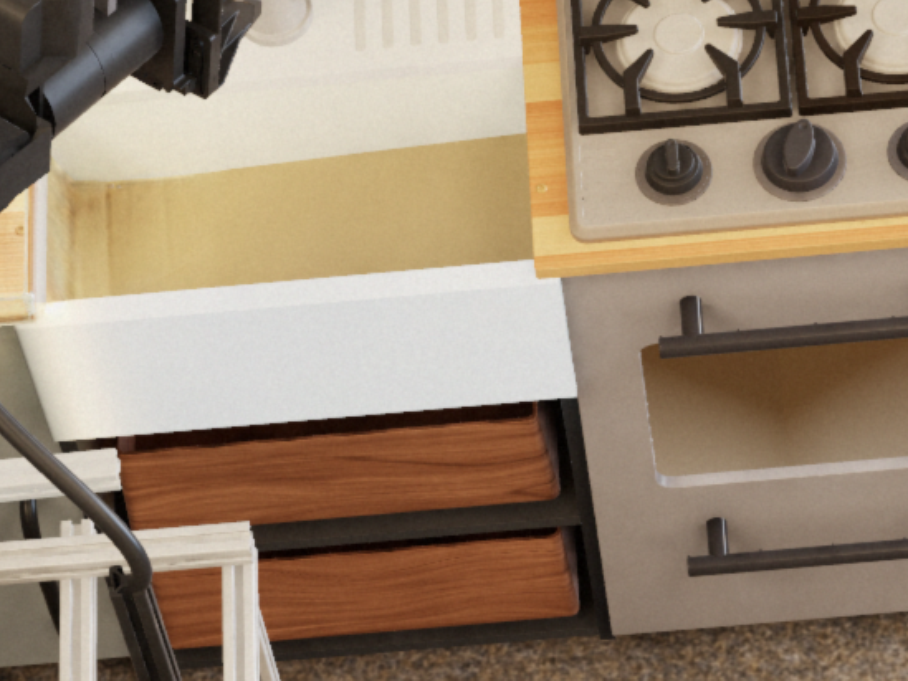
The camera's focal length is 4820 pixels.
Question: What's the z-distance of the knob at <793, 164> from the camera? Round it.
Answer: Roughly 3.0m from the viewpoint.

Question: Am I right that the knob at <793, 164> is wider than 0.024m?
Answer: yes

